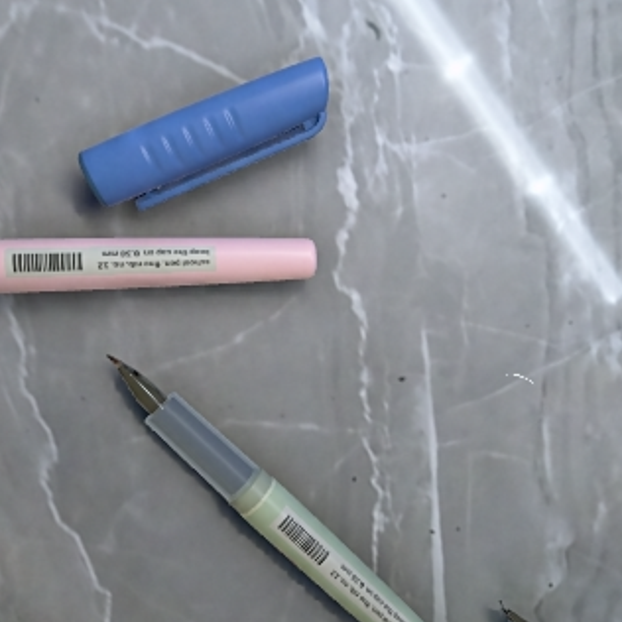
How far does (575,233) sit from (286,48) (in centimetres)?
9.1

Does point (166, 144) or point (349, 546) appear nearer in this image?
point (166, 144)

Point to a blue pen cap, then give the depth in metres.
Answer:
[199,156], 0.136 metres

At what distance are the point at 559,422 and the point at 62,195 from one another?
0.14 meters

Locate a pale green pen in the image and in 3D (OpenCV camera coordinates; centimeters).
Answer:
(187, 441), at (-2.9, 3.1, 13.9)

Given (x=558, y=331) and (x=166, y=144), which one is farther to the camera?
(x=558, y=331)

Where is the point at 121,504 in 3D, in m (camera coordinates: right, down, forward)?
(-0.048, 0.049, 0.149)

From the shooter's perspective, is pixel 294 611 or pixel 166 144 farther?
pixel 294 611

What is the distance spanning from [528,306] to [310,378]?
6.3 cm

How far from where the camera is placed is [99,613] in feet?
0.49

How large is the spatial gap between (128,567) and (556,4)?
7.21 inches

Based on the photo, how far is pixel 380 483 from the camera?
15.8 centimetres

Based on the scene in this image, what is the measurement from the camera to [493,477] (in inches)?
6.40

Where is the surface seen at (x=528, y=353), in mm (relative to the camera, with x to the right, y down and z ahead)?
(60, 12, 162)

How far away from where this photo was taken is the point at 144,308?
147 mm

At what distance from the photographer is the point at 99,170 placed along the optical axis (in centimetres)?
13.1

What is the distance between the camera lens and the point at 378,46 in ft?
0.50

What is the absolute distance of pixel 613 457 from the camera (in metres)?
0.17

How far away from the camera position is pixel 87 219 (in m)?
0.14
